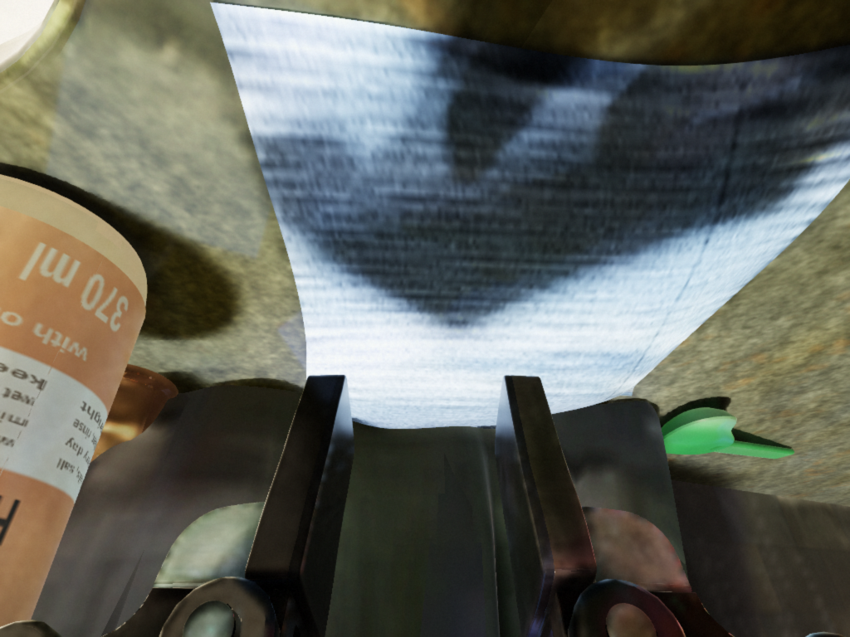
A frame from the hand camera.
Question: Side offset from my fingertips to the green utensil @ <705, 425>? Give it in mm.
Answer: 158 mm right.

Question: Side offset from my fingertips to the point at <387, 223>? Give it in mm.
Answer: 11 mm left.

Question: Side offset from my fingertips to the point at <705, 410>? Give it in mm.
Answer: 153 mm right.

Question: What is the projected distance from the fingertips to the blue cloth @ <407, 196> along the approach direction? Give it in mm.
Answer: That'd be 59 mm.

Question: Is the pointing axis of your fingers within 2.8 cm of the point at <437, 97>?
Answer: No

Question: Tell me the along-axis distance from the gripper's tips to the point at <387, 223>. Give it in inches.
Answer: Approximately 2.4 in.

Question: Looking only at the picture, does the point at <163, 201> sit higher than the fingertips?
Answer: Yes.

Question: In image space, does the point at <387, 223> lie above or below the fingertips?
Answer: In the image, the point at <387, 223> is above the fingertips.

